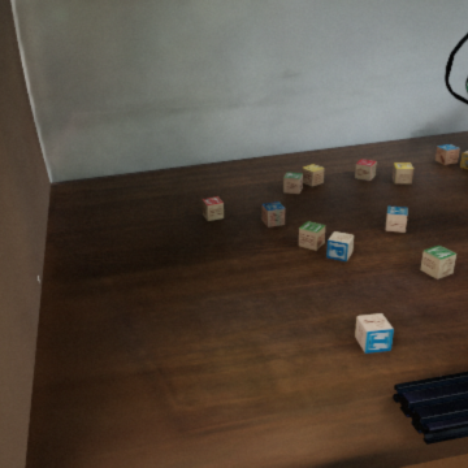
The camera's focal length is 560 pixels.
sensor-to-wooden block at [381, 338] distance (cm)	61.1
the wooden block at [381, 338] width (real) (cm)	4.3
